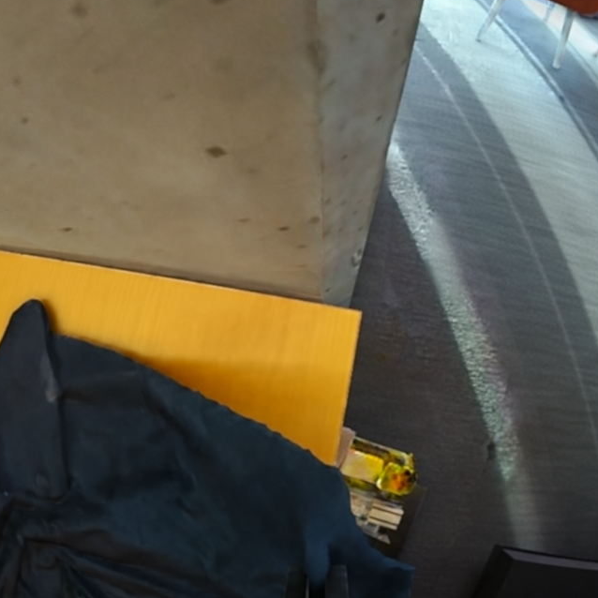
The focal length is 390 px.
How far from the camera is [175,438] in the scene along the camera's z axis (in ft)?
0.70

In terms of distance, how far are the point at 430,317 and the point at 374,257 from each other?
0.23 meters

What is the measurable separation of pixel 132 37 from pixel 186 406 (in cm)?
17.8

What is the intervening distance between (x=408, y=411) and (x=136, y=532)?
83.4cm

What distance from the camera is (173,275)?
0.30m

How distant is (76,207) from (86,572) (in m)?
0.27

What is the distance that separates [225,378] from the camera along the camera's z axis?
0.26 metres

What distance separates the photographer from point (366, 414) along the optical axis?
943 millimetres

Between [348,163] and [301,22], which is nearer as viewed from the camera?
[301,22]

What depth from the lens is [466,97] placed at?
1.19 meters

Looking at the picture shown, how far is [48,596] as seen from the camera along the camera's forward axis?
0.21 meters

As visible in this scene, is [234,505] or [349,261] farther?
[349,261]

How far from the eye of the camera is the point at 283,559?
143mm

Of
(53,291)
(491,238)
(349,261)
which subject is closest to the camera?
(349,261)

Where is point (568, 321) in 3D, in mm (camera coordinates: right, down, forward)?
(809, 59, 962)

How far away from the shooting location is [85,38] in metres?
0.07

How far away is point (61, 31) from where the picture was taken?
7.1cm

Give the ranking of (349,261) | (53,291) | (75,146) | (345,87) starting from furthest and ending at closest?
(53,291), (349,261), (75,146), (345,87)

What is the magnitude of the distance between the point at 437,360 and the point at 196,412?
883 mm

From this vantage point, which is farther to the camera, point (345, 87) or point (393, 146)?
point (393, 146)

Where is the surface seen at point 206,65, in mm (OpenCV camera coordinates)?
(-24, -59, 84)

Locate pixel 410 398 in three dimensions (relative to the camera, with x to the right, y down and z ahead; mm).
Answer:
(286, 258, 945)

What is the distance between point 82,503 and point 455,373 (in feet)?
3.05
